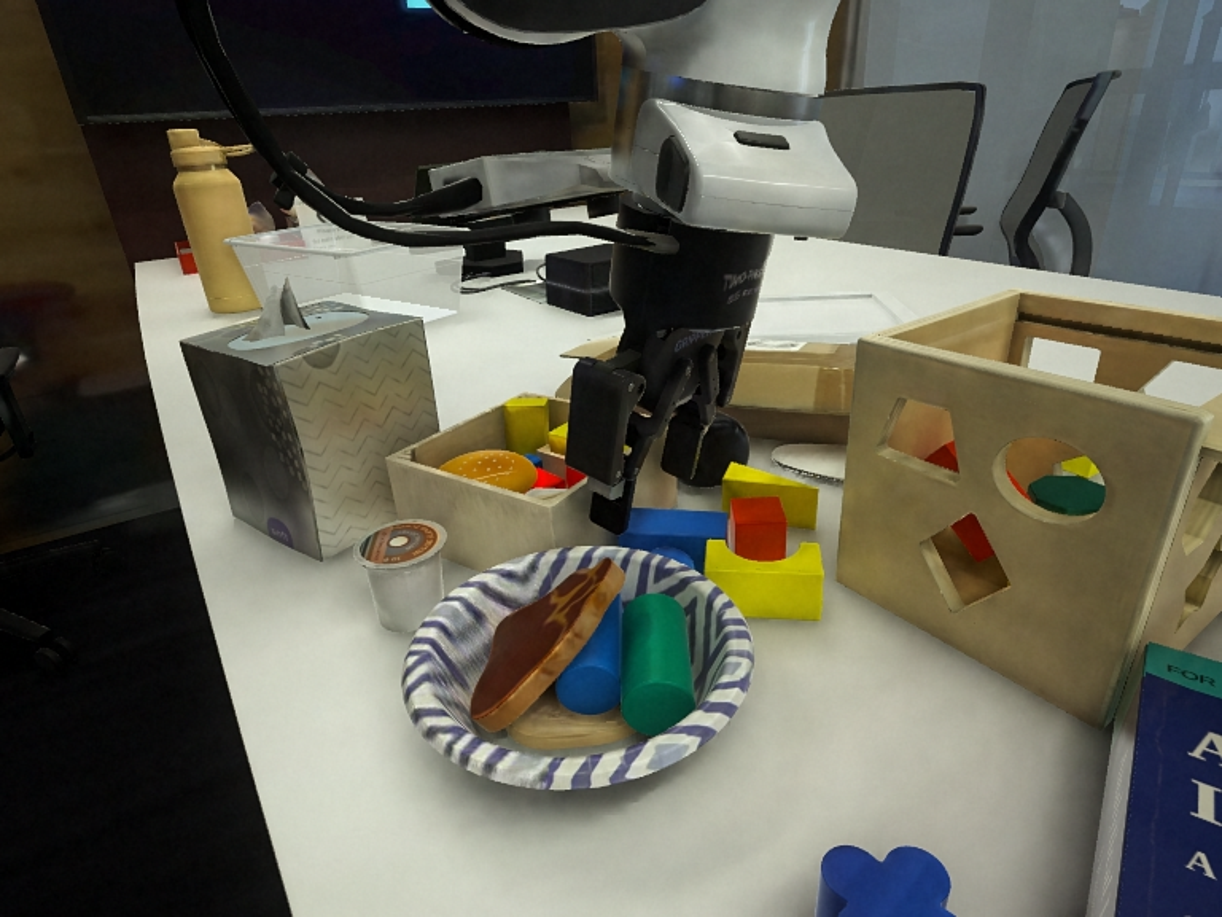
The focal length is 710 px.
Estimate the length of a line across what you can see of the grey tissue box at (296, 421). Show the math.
Actual span ≈ 15.4 cm
Endpoints: (213, 448), (432, 379)
Span in the image = sqrt((432 - 213)^2 + (448 - 379)^2) = 230 px
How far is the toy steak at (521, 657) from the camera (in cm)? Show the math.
Actual span ≈ 9.0 cm
Endpoints: (471, 714), (610, 558)
Span in the image = sqrt((610 - 471)^2 + (714 - 558)^2) = 209 px
Distance = focal length * actual span / span in the image = 710 * 9.0 / 209 = 30.6 cm
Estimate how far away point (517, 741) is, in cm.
30.5
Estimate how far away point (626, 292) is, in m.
0.334
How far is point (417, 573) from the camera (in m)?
0.369
